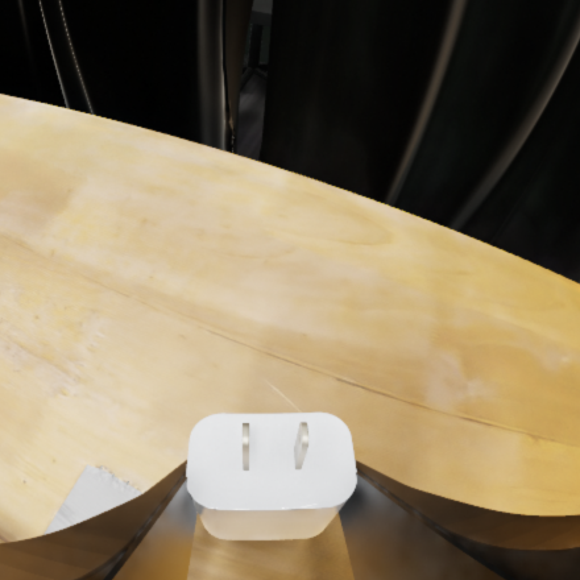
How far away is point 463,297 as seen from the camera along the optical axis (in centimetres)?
26.4

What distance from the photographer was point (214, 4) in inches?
9.46

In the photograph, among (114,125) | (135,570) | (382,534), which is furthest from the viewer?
(114,125)

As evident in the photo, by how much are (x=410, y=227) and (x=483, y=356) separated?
0.364ft

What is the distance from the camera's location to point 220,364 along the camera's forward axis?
8.25 inches

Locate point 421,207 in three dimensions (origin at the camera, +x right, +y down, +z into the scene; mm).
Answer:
(133, -79, 379)

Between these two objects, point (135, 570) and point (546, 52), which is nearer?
point (135, 570)

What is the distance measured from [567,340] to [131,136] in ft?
1.288

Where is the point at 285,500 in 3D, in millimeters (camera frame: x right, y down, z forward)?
(0, 50, 86)

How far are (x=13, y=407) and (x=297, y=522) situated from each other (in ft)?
0.540

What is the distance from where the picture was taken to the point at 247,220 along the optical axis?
268 millimetres

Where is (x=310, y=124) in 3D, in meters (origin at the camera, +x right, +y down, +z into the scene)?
(0.017, -0.125, 0.285)

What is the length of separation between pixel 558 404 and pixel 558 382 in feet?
0.054

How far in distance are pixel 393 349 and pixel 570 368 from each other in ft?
0.497

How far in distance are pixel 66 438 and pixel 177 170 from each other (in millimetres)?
205

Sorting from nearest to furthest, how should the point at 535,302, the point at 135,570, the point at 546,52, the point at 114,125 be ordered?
the point at 135,570 → the point at 546,52 → the point at 535,302 → the point at 114,125

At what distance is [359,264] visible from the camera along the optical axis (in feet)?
0.866

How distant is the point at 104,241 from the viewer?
0.778 ft

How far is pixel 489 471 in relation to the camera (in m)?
0.199

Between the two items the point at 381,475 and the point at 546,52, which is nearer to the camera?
the point at 381,475

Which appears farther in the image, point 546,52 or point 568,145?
point 568,145

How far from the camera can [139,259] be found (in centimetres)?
23.5

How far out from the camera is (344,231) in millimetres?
278
